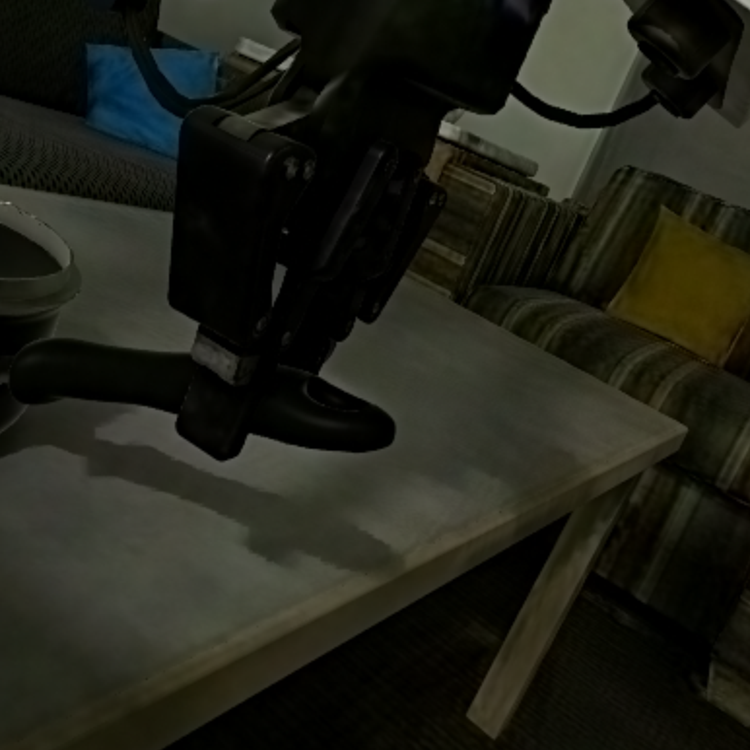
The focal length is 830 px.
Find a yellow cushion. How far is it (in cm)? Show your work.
Pixel: (723, 280)
Edge pixels: (637, 261), (747, 318)
Apparent size = sqrt((747 - 637)^2 + (318 - 261)^2) = 124 px
Actual size ≈ 23.4 cm
Distance from the camera = focal length * actual size / apparent size = 830 * 23.4 / 124 = 156.6 cm
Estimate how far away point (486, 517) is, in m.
0.492
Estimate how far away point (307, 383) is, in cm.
26.1
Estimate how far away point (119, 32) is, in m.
1.580
